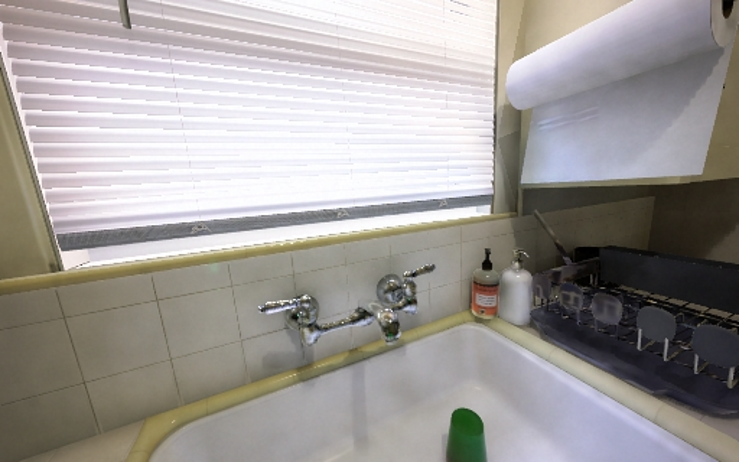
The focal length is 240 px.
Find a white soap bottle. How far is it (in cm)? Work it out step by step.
Location: (517, 308)
Edge pixels: (516, 268), (516, 324)
Span in pixels = 324 - 268 = 56 px
Physical span ~ 14.5 cm
Distance from the camera = focal length * physical span / span in pixels = 240 * 14.5 / 56 = 62.1 cm
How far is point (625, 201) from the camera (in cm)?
98.4
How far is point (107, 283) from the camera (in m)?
0.37
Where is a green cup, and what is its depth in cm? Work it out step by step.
Location: (464, 430)
Edge pixels: (447, 434), (484, 434)
Span in pixels = 484 - 447 = 37 px
Physical span ~ 6.6 cm
Distance from the camera = focal length * physical span / span in pixels = 240 * 6.6 / 37 = 42.8 cm
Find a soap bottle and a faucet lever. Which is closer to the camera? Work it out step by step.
Soap bottle: at (484, 289), depth ~ 62.5 cm
Faucet lever: at (267, 311), depth ~ 38.2 cm
Depths: 38.2 < 62.5
Closer: faucet lever
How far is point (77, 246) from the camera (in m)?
0.36
